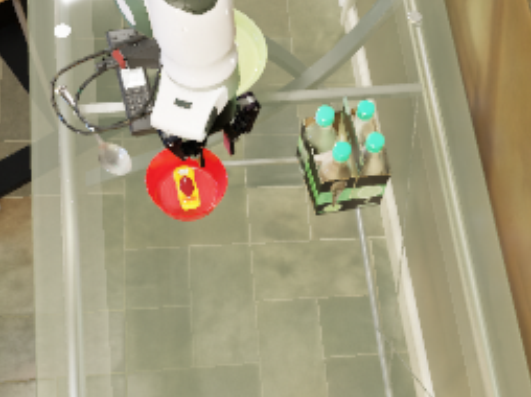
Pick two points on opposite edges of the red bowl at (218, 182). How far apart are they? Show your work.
Real size ≈ 11.9 cm
Edges: (146, 184), (227, 184)
Size in the image = 227 - 146 = 81 px
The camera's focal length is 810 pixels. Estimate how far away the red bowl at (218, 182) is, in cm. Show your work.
Distance from the camera = focal length · real size / size in the image = 810 · 11.9 / 81 = 119.0 cm
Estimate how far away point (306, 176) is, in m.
1.27
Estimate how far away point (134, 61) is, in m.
1.00
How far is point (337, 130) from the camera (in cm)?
126.6
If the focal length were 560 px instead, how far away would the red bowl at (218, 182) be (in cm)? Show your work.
Distance from the camera = focal length · real size / size in the image = 560 · 11.9 / 81 = 82.3 cm
